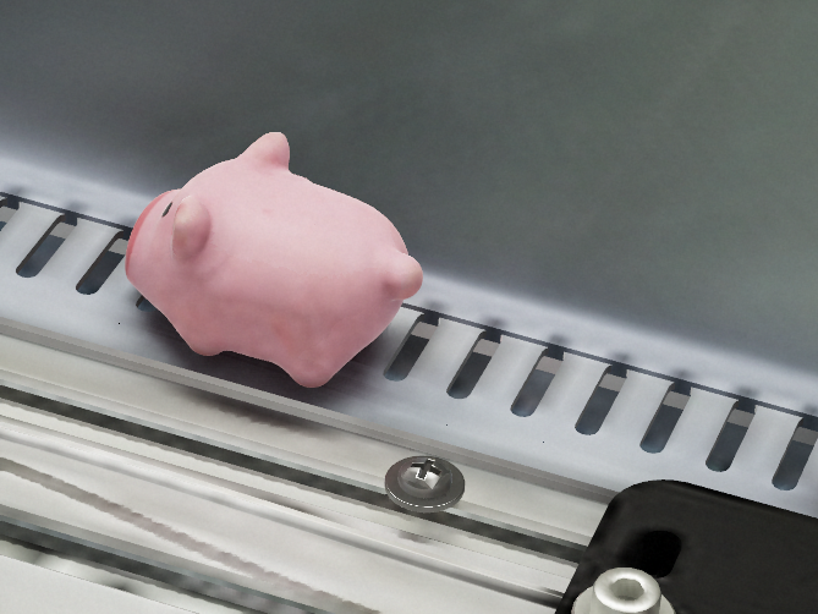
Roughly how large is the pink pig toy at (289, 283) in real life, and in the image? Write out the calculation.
Real span ~ 3.9 cm
Opposite edges: (192, 178), (355, 355)
Span in pixels = sqrt((355 - 192)**2 + (355 - 178)**2) = 241 px
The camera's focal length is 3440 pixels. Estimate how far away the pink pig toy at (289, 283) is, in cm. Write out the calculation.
Depth = focal length * real span / span in pixels = 3440 * 3.9 / 241 = 55.7 cm
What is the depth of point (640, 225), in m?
0.595
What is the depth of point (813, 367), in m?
0.567
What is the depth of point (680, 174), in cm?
60.8
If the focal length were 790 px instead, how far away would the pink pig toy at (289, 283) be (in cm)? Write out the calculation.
Depth = focal length * real span / span in pixels = 790 * 3.9 / 241 = 12.8 cm
